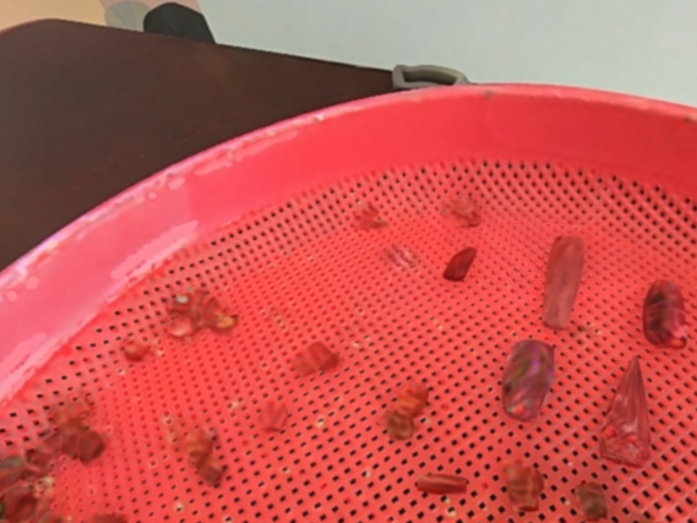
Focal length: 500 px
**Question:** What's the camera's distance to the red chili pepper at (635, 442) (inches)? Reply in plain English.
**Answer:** 7.6 inches.

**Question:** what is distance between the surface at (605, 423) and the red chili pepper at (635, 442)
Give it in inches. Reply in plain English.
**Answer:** About 0.6 inches, straight-line.

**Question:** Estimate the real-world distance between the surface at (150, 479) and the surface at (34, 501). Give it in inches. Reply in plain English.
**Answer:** Somewhere around 2.1 inches.

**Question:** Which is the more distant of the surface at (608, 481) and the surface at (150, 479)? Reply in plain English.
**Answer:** the surface at (150, 479)

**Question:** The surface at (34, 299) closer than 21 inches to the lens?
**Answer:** Yes

